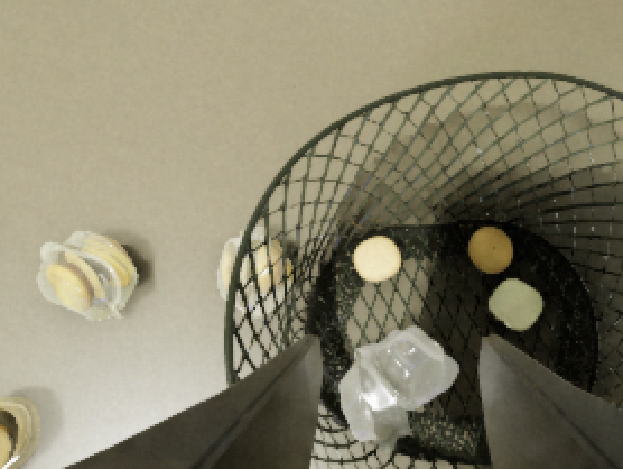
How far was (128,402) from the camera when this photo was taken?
0.960 ft

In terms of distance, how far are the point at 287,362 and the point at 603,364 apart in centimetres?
25.1

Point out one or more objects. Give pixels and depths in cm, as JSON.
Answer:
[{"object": "black mesh basket", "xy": [554, 254], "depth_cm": 29.5}, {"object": "empty wrapper", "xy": [377, 418], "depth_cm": 28.0}]

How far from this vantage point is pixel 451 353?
11.40 inches

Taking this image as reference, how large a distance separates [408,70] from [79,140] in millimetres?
186

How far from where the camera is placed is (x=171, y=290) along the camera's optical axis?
0.997 ft

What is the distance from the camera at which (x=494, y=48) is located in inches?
12.99

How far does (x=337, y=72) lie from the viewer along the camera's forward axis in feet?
1.082

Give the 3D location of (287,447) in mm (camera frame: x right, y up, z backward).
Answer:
(-2, -31, -90)

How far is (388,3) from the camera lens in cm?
34.0

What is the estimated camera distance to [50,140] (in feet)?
1.070

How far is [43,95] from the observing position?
333 mm

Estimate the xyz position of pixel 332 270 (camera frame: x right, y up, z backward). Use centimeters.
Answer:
(1.5, -1.6, -29.8)
